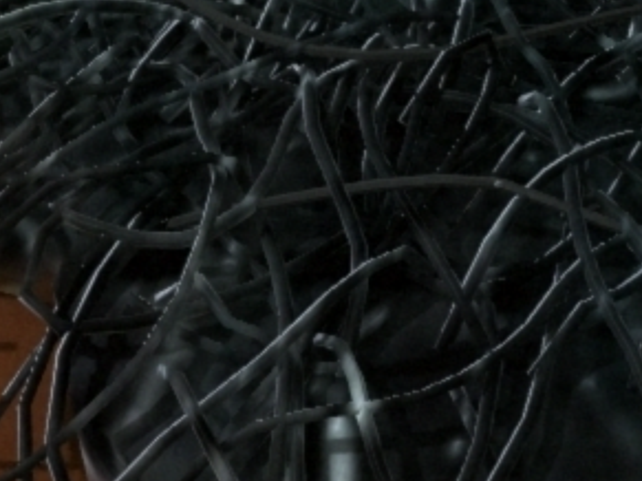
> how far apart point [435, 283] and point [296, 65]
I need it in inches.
Between point [435, 283] and point [296, 65], the distance is 1 inch.
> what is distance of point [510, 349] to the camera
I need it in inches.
Point [510, 349] has a depth from the camera of 12 inches.
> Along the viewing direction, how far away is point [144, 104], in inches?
The distance between the camera and point [144, 104] comes out to 13 inches.
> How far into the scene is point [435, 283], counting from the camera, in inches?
From the viewpoint of this photo, point [435, 283] is 12 inches away.
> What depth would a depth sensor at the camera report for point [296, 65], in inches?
The scene depth at point [296, 65] is 13 inches.
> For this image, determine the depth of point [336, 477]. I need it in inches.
From the viewpoint of this photo, point [336, 477] is 12 inches away.
